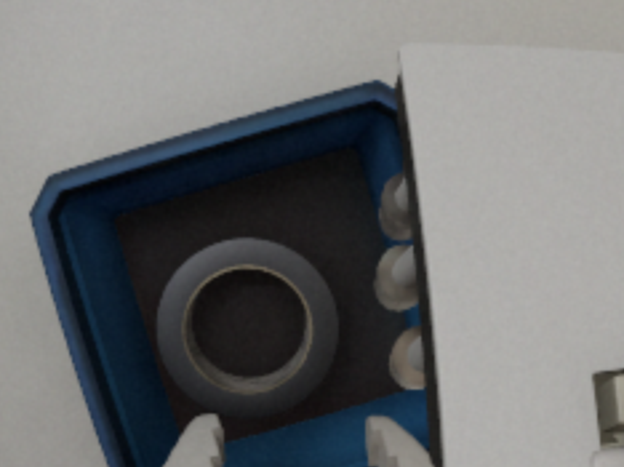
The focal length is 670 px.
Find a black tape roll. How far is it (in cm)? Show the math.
Location: (278, 262)
Endpoints: (154, 328), (338, 328)
Apparent size = 338 − 154 = 184 px
Actual size ≈ 5.9 cm
Depth = focal length × actual size ÷ apparent size = 670 × 5.9 ÷ 184 = 21.5 cm
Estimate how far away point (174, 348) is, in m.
0.21
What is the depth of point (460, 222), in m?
0.05
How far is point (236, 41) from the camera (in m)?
0.23
